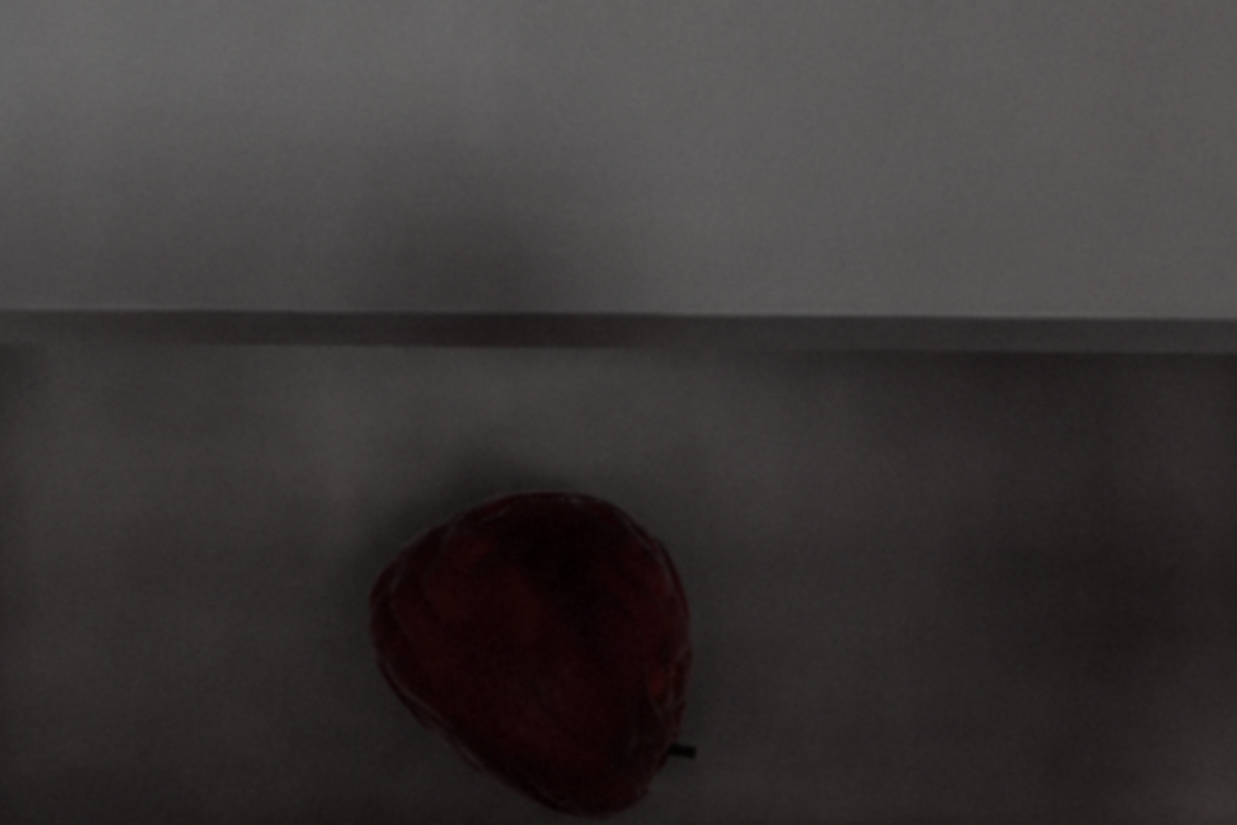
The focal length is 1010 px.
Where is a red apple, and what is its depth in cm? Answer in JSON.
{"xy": [542, 595], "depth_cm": 19.8}
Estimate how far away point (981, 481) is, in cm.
26.5
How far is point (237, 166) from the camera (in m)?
0.102
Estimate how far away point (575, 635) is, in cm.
19.7
